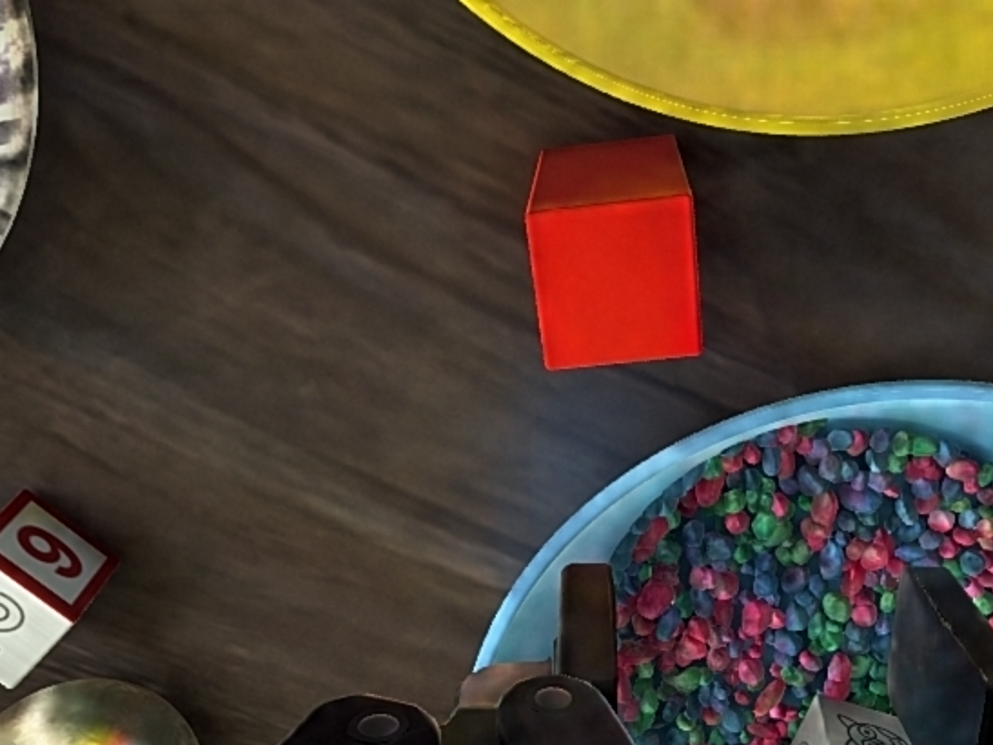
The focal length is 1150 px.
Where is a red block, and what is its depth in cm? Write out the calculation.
Pixel: (614, 244)
Opposite edges: (532, 260), (695, 243)
Size in the image = √((695 - 532)² + (260 - 243)²) = 164 px
Real size ≈ 2.8 cm
Depth = focal length × real size / size in the image = 1150 × 2.8 / 164 = 19.6 cm
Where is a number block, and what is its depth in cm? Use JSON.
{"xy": [22, 575], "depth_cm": 27.1}
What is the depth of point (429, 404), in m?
0.28
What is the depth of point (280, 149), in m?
0.25
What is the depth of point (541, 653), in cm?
26.1
